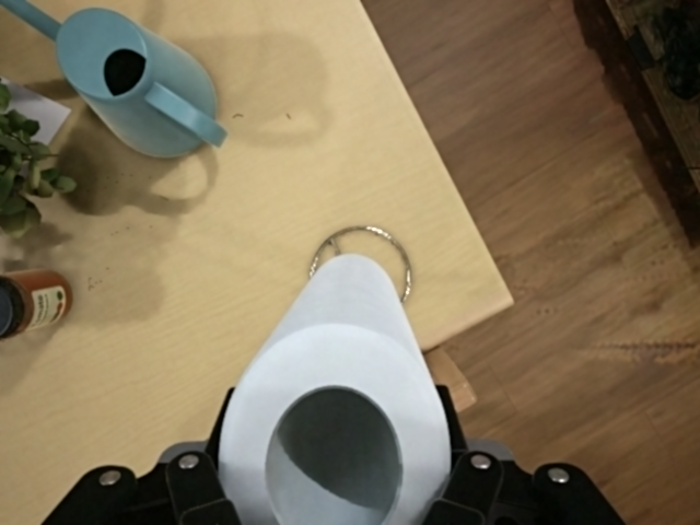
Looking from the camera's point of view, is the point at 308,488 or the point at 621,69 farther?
the point at 621,69

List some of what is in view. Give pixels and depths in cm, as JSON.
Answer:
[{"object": "jar", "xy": [51, 292], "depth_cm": 67.0}, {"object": "teal watering can", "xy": [133, 73], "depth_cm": 70.1}, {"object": "potted green plant", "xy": [15, 138], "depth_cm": 56.9}]

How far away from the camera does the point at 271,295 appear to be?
0.730 metres

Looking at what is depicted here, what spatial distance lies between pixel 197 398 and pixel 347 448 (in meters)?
0.569

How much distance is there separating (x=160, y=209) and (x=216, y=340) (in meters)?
0.187

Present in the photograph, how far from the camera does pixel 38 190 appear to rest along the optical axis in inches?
23.78

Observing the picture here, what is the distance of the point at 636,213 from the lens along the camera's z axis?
1479mm

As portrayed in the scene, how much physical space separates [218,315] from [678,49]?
1.235m

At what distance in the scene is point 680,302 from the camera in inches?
58.89

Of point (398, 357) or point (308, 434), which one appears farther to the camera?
point (308, 434)

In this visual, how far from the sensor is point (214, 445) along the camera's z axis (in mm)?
155

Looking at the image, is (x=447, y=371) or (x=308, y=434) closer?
(x=308, y=434)

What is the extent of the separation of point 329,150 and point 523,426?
3.618 ft

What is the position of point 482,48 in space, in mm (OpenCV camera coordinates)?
(348, -560, 1443)

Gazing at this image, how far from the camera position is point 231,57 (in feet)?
2.332

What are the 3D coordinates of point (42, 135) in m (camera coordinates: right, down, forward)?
(-0.396, -0.164, 0.708)

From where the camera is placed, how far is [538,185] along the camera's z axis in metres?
1.467

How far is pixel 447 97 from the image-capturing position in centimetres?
144.8
